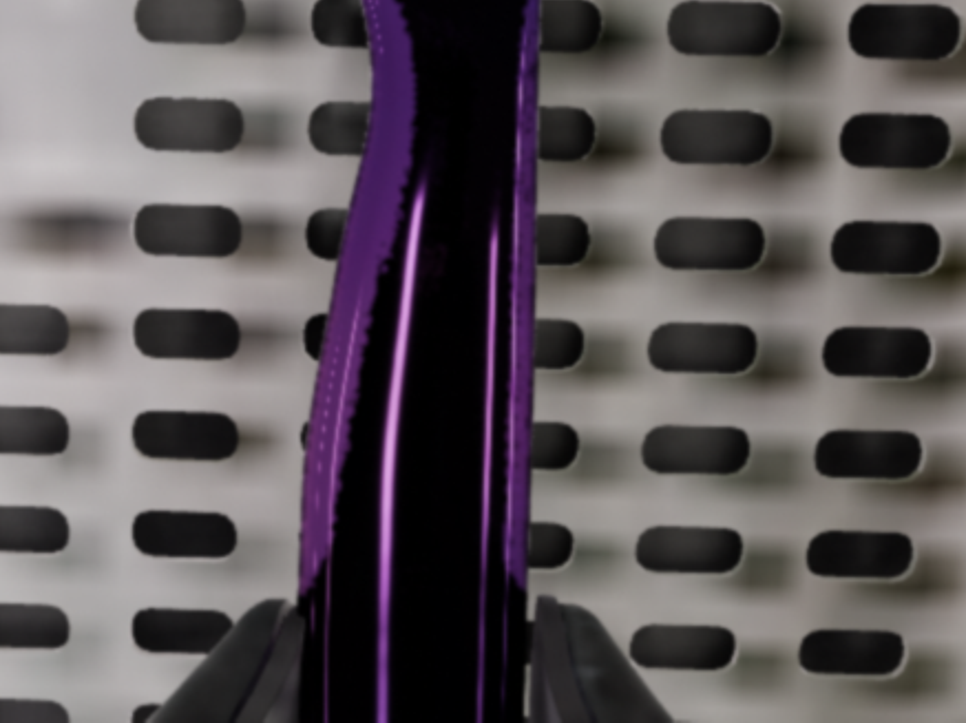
Q: What is the Euclidean distance from the gripper fingertips to the white basket at <5, 74>?
A: Around 5.7 cm, I'd say.
